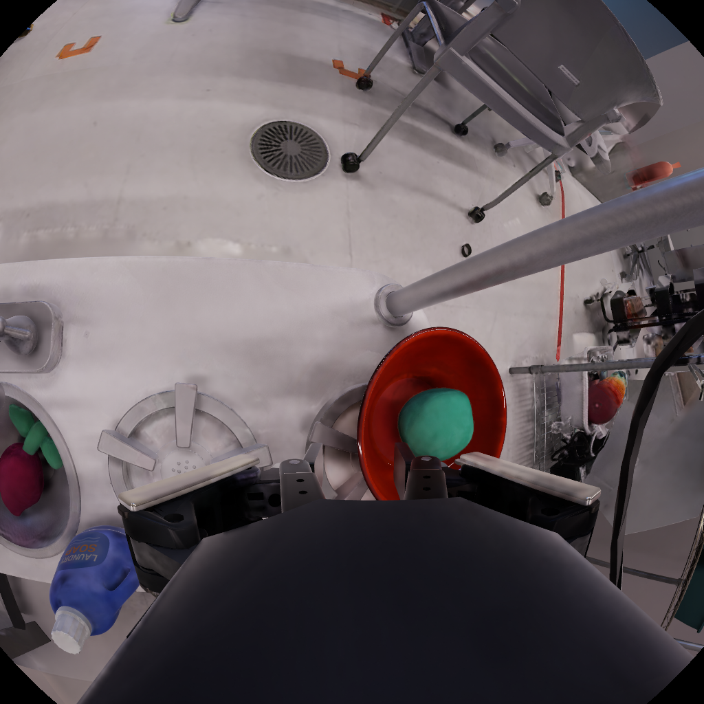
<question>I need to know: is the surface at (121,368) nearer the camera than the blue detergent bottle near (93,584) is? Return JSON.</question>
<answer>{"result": false}</answer>
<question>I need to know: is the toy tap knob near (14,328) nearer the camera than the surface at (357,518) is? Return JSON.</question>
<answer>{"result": false}</answer>
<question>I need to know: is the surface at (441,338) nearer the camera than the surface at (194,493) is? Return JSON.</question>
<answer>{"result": false}</answer>
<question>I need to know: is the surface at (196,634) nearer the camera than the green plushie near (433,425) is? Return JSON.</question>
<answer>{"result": true}</answer>
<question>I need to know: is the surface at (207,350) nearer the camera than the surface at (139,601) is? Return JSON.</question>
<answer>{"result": true}</answer>
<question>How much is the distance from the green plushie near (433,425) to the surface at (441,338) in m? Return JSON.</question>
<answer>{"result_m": 0.072}</answer>
